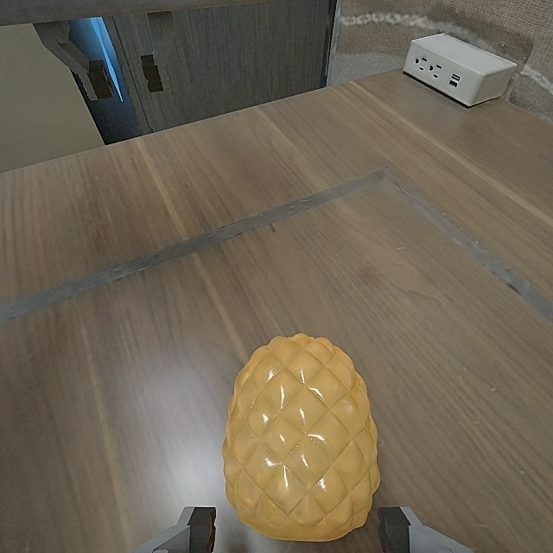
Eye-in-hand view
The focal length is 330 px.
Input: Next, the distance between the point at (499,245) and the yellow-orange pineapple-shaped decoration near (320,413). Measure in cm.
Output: 28.0 cm
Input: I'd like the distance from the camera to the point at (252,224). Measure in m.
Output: 0.346 m
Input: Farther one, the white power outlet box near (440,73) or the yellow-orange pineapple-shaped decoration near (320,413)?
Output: The white power outlet box
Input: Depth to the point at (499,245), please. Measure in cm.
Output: 32.7 cm
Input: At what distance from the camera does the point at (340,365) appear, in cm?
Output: 17.8 cm
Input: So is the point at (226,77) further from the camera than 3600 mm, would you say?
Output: No
